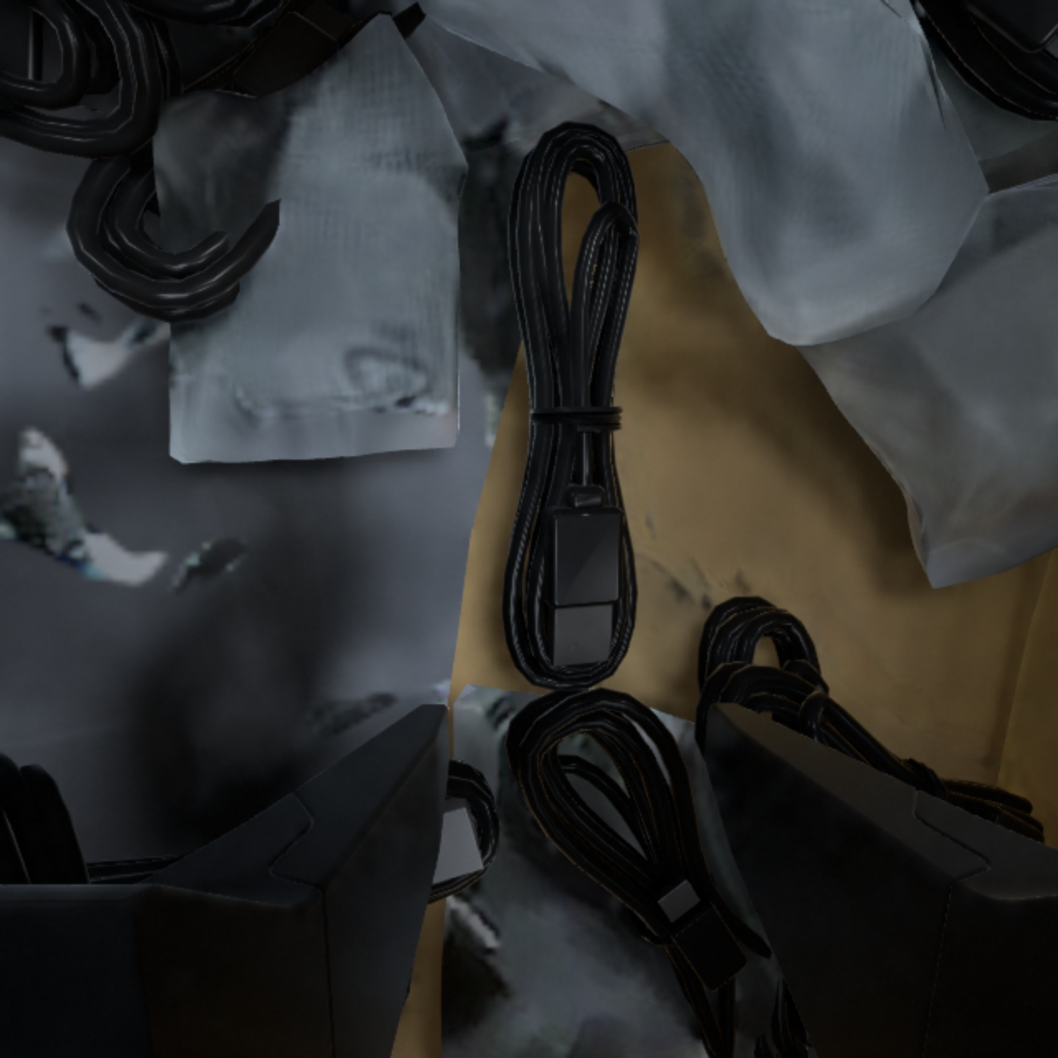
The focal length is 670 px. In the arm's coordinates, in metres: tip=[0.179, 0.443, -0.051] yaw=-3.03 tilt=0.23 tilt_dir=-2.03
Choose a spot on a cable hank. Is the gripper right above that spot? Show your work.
Cable hank: pixel (653, 817)
Going straight down, the gripper lands at: (572, 729)
Error right in the picture ≈ 0.016 m
Error up in the picture ≈ -0.018 m
Picture right, in the arm's axes = (cos(yaw), sin(yaw)) = (cos(-3.03), sin(-3.03)) = (-0.994, -0.111)
Picture up, in the arm's axes = (-sin(yaw), cos(yaw)) = (0.111, -0.994)
Move = error right * picture right + error up * picture up = 0.016 * (-0.994, -0.111) + (-0.018) * (0.111, -0.994) = (-0.018, 0.016) m
Goal = tip + move = (0.179, 0.443) + (-0.018, 0.016) = (0.161, 0.459) m
Length of the move = sqrt((-0.018)^2 + 0.016^2) = 0.024 m
Lined up (within 0.02 m)? 0.024 >= 0.02, so no
